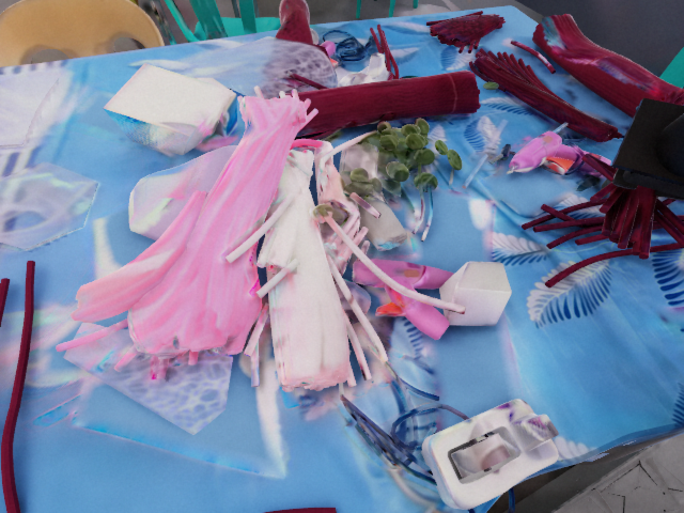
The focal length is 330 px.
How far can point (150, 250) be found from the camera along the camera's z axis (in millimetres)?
306

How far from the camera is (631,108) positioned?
53.0 centimetres

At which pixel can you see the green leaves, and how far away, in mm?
(393,153), 473 mm

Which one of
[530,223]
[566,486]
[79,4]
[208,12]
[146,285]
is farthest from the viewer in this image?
[208,12]

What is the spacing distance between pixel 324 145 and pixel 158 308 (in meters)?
0.314

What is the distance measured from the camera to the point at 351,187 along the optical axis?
40.4cm

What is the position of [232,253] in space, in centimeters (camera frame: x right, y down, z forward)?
(-10.4, -0.3, 31.5)

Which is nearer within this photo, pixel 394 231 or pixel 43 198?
pixel 394 231

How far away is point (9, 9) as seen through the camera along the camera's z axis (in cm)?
75.7

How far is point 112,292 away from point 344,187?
0.262 m

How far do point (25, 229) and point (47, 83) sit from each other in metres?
0.398

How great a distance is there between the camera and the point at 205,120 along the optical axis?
46.6cm

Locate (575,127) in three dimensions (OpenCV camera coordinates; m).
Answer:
(0.362, -0.200, 0.514)

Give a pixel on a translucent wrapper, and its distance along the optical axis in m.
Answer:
(36,192), 0.472 m

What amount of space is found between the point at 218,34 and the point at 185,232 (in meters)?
1.397

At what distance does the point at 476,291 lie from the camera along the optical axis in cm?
31.6

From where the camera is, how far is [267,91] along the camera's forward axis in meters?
0.548

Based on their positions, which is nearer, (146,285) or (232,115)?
(146,285)

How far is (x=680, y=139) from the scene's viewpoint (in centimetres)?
26.2

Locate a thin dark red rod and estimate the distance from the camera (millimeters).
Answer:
[29, 301], 369 millimeters
